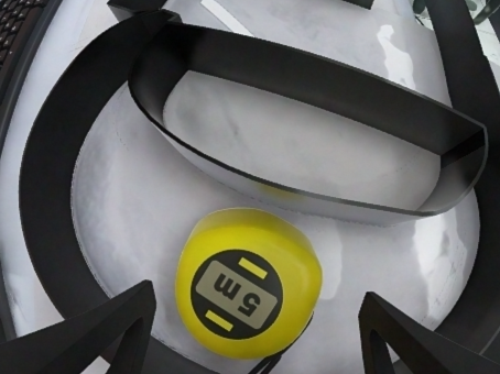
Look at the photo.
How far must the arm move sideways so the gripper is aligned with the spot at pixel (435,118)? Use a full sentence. Centering the tool tip on the spot at pixel (435,118) calls for a sideways translation of 8.9 cm to the right.
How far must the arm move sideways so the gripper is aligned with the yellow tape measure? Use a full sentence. Centering the tool tip on the yellow tape measure calls for a sideways translation of 0.3 cm to the left.
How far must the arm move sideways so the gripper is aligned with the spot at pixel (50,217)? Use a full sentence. Centering the tool tip on the spot at pixel (50,217) calls for a sideways translation of 12.4 cm to the left.
